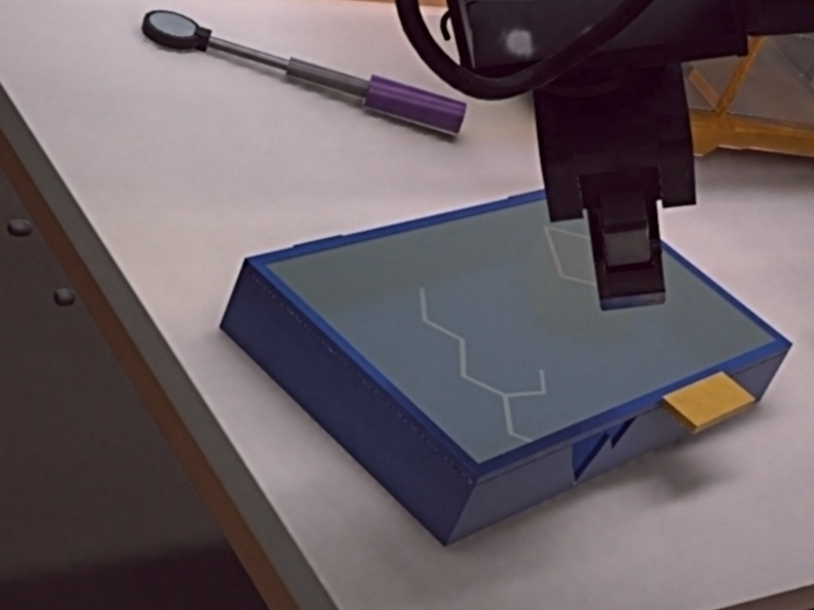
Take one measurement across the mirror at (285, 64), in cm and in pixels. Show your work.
Physical size ≈ 18.4 cm
Endpoints: (142, 20), (463, 120)
Size in the image = √((463 - 142)² + (120 - 20)²) = 336 px
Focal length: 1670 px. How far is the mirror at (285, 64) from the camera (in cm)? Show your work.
Depth = focal length × physical size / size in the image = 1670 × 18.4 / 336 = 91.5 cm
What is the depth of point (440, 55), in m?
0.525
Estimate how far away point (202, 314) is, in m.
0.720
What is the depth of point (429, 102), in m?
0.939
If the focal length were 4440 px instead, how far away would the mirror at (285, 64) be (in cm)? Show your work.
Depth = focal length × physical size / size in the image = 4440 × 18.4 / 336 = 243.1 cm
